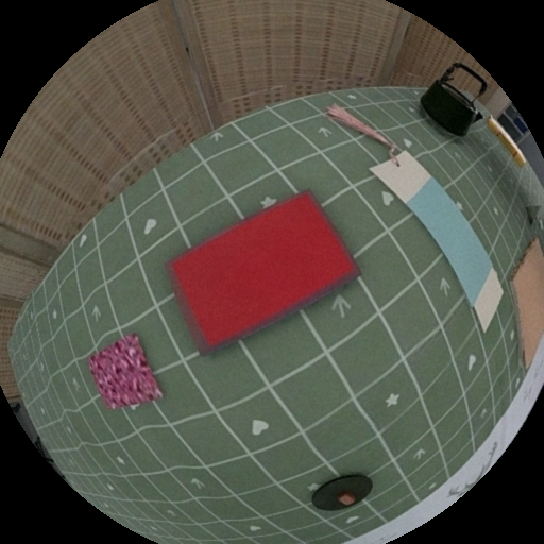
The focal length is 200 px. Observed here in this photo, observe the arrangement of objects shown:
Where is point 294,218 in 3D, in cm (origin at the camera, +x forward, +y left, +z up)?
(13.6, -1.6, 3.7)

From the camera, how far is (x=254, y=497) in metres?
0.104

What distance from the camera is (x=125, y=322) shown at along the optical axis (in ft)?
0.460

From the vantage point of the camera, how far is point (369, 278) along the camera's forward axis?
0.140 m

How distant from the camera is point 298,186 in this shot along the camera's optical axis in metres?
0.157

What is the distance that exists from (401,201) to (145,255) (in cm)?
23.3

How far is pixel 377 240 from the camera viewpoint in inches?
5.72

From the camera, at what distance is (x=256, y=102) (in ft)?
1.142

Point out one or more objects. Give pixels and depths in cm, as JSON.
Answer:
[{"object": "black teapot lid", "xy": [338, 489], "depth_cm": 9.6}, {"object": "red book", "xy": [242, 283], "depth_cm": 12.9}, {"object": "pink mottled square", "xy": [132, 384], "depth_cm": 12.7}]

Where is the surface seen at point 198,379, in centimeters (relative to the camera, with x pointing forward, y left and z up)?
(13.0, 5.5, -8.1)

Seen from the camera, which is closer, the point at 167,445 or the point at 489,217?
the point at 167,445

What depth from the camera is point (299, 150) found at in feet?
0.541

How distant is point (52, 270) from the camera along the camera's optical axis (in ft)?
0.511

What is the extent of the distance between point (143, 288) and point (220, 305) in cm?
7.6

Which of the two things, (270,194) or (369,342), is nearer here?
(369,342)

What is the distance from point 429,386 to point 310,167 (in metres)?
0.222

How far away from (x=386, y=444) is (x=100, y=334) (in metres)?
0.280
